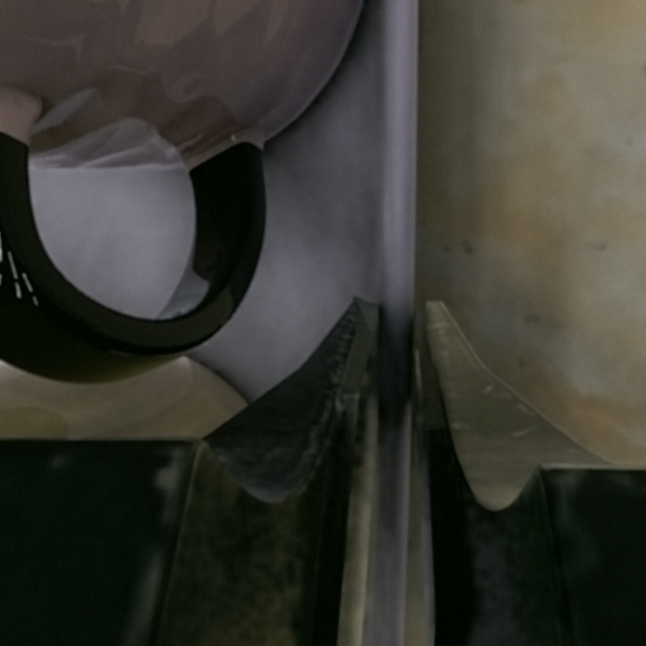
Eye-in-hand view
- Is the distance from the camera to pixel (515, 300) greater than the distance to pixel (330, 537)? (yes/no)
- Yes.
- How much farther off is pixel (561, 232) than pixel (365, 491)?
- 2.1 inches.
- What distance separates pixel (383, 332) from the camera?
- 5.6 inches.
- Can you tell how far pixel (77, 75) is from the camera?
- 3.9 inches.
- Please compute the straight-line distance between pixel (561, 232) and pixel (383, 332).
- 2.2 inches.
